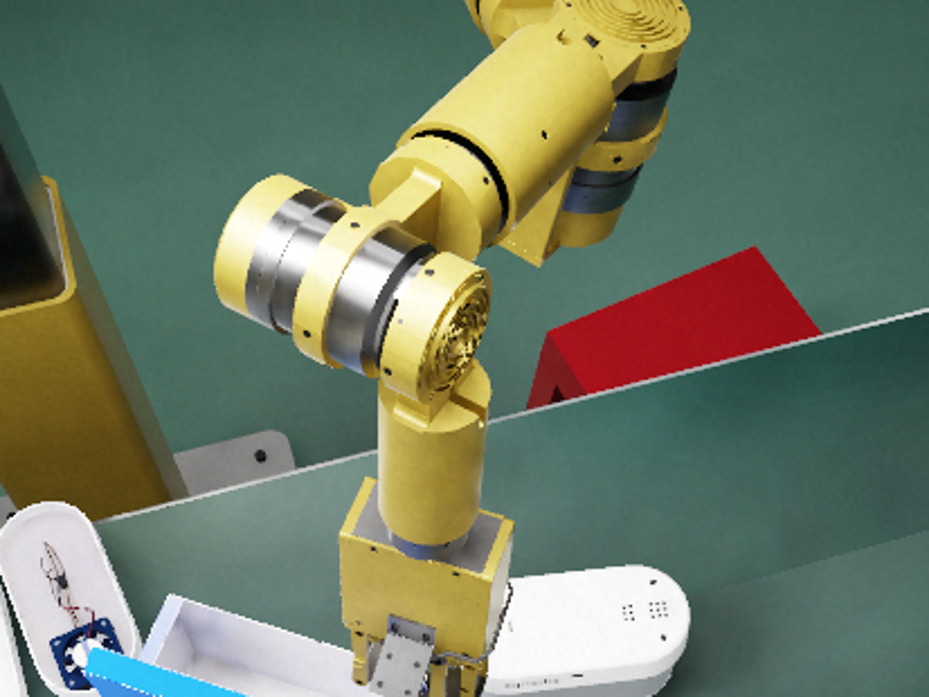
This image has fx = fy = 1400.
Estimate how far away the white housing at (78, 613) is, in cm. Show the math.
Physical span ≈ 7.7 cm
Edge pixels: (24, 636), (123, 595)
Apparent span = √((123 - 24)² + (636 - 595)²) = 107 px
Depth = focal length × physical span / apparent span = 1400 × 7.7 / 107 = 100.7 cm
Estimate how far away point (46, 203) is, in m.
1.301
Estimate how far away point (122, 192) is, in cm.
232.7
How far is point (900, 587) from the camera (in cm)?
114.8
